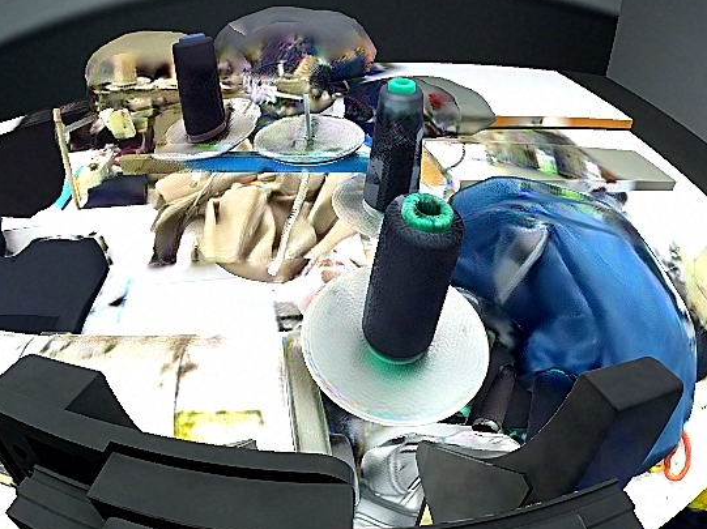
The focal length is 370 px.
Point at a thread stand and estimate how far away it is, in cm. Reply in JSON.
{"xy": [429, 376], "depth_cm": 20.5}
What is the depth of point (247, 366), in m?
0.215
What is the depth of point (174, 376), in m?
0.201
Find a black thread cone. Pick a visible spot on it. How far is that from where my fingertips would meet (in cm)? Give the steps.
Where the fingertips would meet: at (337, 450), depth ≈ 13.5 cm
Black thread cone: at (426, 234), depth ≈ 16.0 cm
Ahead = object depth - fingertip depth = 16.0 - 13.5 = 2.5 cm
Right of the fingertips ≈ 4.0 cm
Down from the fingertips ≈ -9.2 cm
Total distance = sqrt(ahead^2 + right^2 + down^2) = sqrt(2.5^2 + 4.0^2 + (-9.2)^2) = 10.3 cm
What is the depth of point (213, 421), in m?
0.180
